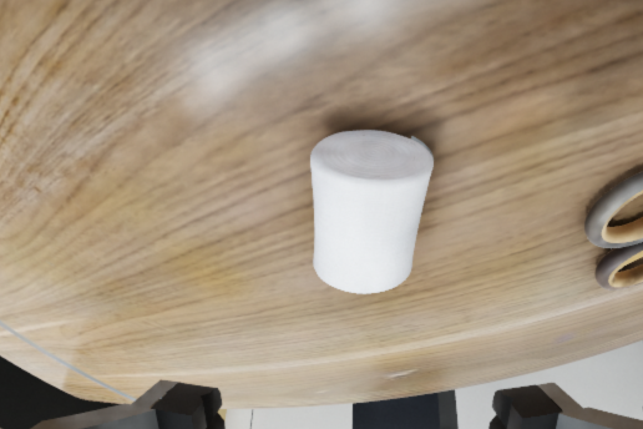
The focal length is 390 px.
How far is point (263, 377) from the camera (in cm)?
28.9
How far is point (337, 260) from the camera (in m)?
0.125
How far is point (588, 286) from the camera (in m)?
0.181
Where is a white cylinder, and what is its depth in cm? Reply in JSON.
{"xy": [381, 185], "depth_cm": 9.8}
